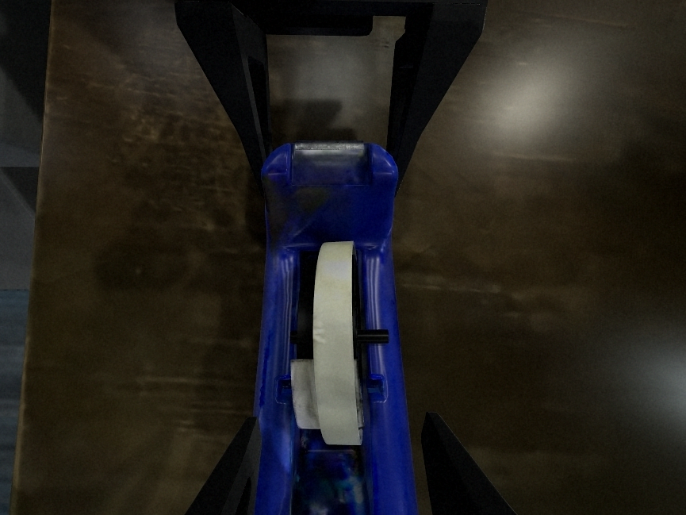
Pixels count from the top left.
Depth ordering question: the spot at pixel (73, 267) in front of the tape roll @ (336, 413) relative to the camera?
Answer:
nope
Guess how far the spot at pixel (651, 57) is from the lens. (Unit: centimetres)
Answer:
23.6cm
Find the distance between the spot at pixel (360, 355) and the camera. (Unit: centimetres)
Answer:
17.9cm
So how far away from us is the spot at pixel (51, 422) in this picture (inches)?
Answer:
8.5in
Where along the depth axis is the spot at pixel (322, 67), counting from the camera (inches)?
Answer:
8.8in
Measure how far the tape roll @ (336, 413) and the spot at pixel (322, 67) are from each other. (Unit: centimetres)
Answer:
21.3cm
